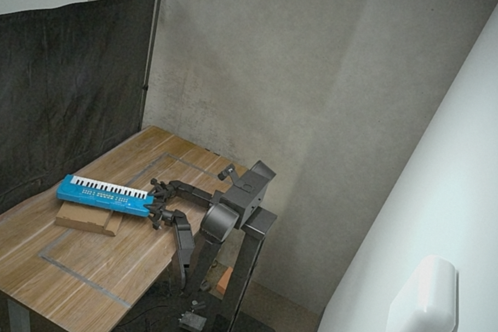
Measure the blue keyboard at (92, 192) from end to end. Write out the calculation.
True size ≈ 39.5 cm
Edge pixels: (59, 185), (144, 204)
Size in pixels = √((144 - 59)² + (204 - 185)²) = 87 px
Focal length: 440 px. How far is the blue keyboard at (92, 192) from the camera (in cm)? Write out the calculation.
Depth = focal length · true size / size in pixels = 440 · 39.5 / 87 = 199.8 cm
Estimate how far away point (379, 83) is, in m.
2.231
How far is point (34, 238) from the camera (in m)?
1.942
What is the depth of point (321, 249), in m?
2.862
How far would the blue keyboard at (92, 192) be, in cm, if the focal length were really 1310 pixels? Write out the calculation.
Depth = focal length · true size / size in pixels = 1310 · 39.5 / 87 = 594.8 cm
